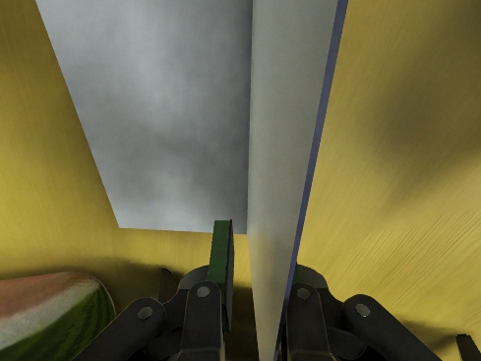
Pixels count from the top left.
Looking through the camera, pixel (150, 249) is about 335 millimeters away.
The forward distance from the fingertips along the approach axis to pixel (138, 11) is 111 millimeters.
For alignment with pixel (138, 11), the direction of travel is left.
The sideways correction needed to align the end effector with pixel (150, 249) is 135 millimeters to the left.
